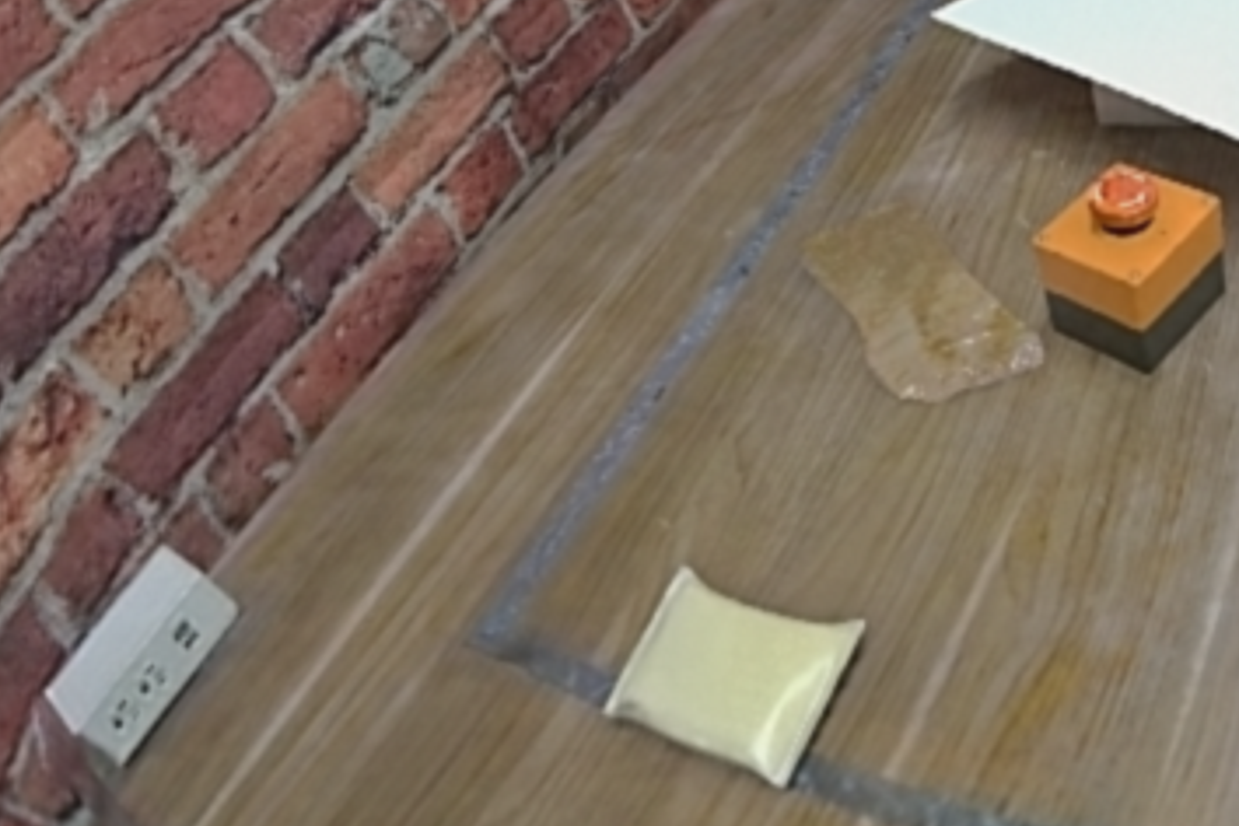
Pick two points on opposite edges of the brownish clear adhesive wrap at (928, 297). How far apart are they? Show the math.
Physical size ≈ 7.8 cm
Opposite edges: (861, 340), (968, 273)
Size in pixels = √((968 - 861)² + (340 - 273)²) = 126 px
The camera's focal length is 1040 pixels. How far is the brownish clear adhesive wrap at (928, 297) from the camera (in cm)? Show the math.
Depth = focal length · physical size / size in pixels = 1040 · 7.8 / 126 = 64.4 cm
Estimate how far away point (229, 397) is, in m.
0.69
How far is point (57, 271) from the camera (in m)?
0.56
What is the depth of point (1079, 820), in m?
0.36
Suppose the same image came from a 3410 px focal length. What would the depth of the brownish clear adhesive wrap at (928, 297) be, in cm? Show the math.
Depth = focal length · physical size / size in pixels = 3410 · 7.8 / 126 = 211.1 cm
